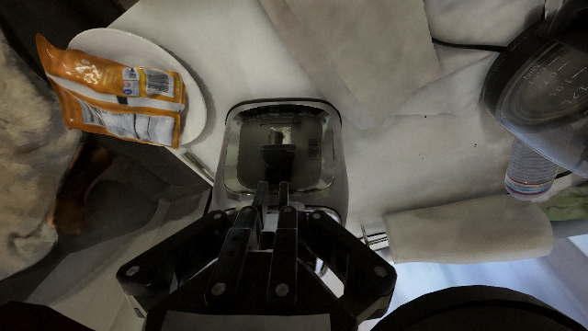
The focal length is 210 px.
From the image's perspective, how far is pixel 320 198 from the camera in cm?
19.9

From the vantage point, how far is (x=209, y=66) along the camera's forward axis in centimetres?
28.3

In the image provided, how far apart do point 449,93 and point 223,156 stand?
1.080 feet

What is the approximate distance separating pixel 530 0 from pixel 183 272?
41.4 centimetres

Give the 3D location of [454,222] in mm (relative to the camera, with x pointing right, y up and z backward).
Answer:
(343, -123, -452)

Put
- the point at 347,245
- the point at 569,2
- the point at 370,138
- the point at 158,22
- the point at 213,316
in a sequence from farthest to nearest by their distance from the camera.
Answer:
the point at 370,138 > the point at 158,22 > the point at 569,2 > the point at 347,245 > the point at 213,316

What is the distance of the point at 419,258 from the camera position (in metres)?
0.465

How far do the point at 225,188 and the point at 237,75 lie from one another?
0.552ft

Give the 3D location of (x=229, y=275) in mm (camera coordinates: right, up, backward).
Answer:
(-28, -47, -90)

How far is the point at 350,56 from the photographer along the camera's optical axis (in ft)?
0.777

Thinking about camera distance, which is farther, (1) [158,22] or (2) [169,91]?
(2) [169,91]

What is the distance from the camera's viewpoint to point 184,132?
34.5cm

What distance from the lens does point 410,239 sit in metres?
0.470

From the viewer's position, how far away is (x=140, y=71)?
0.262 metres

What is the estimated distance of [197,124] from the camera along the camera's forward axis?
0.332 metres

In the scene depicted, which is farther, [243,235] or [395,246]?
[395,246]

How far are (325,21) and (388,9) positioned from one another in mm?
72

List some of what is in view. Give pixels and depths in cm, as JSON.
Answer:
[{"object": "silver fork", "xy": [186, 156], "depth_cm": 38.6}, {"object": "orange snack bag", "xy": [151, 99], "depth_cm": 29.3}, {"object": "white plate", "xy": [192, 126], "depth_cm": 33.6}, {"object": "white paper towel roll", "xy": [489, 225], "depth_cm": 43.0}, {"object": "black power cord", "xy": [495, 48], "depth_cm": 26.2}]
